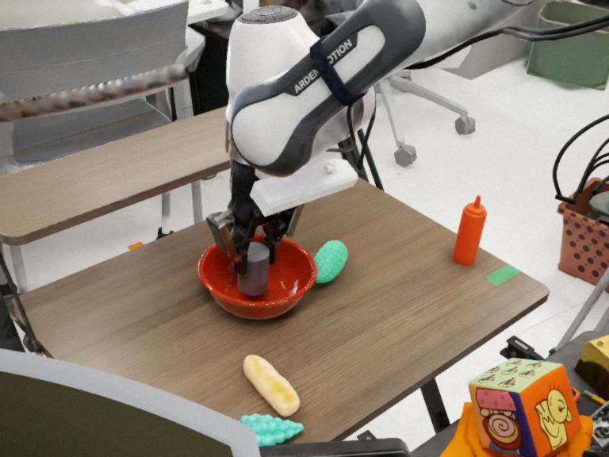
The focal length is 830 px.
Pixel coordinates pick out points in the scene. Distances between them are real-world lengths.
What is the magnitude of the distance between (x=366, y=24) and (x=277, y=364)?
18.69 inches

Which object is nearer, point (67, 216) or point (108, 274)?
point (67, 216)

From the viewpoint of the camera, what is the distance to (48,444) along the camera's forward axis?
17.53 inches

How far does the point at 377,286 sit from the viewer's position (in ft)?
3.881

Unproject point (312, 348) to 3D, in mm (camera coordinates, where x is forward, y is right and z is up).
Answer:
(1066, 10, -155)

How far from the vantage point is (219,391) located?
3.255 ft

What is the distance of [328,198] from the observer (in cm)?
137.3

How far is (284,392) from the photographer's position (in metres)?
0.966

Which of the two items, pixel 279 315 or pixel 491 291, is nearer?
pixel 279 315

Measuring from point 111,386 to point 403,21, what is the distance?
410 millimetres

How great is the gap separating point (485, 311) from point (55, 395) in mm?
789

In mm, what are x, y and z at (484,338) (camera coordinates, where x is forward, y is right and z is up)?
(1109, 242, -147)

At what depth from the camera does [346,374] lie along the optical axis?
103.0cm

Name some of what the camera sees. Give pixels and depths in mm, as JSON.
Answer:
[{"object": "red squeeze bottle", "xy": [464, 243], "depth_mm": 1219}, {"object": "grey cylinder", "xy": [254, 276], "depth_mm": 1103}, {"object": "yellow bread roll", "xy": [276, 383], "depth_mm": 974}, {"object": "green toy bitter gourd", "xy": [338, 251], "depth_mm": 1180}, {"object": "colourful cloth cube", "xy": [518, 406], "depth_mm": 846}, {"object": "cable basket", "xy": [591, 251], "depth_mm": 2328}]

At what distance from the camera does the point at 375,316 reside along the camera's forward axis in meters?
1.127

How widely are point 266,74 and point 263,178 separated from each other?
129 mm

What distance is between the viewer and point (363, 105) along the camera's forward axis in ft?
2.937

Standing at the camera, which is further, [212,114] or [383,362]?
[212,114]
